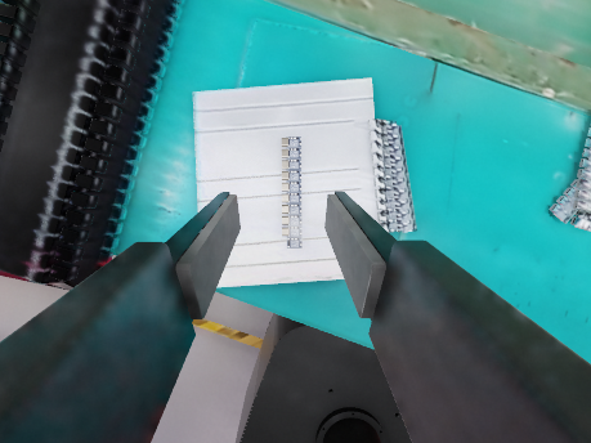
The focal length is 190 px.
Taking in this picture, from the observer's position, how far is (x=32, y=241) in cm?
14.5

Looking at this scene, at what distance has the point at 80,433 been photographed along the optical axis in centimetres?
2.2

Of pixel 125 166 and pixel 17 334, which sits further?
pixel 125 166

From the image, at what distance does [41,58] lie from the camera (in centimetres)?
14.8

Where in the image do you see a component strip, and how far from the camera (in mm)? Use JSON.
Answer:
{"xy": [586, 223], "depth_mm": 218}

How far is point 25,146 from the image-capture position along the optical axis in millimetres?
148

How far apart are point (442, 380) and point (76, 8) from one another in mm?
308

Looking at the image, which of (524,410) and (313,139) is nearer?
(524,410)

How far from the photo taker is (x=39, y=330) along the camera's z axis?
0.068 feet

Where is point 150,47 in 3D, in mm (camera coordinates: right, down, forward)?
(-142, -170, 174)

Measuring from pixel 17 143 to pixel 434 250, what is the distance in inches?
11.62

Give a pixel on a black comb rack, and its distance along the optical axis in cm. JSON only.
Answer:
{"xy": [9, 218], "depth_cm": 14.8}

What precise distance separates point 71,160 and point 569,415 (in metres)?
0.248

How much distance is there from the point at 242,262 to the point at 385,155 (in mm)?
176

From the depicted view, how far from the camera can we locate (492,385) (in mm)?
23

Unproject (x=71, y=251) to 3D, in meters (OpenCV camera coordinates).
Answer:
(-0.182, 0.024, 0.147)

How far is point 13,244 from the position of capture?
0.483 feet

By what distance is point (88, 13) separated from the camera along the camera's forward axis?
144mm

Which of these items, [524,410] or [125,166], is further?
[125,166]
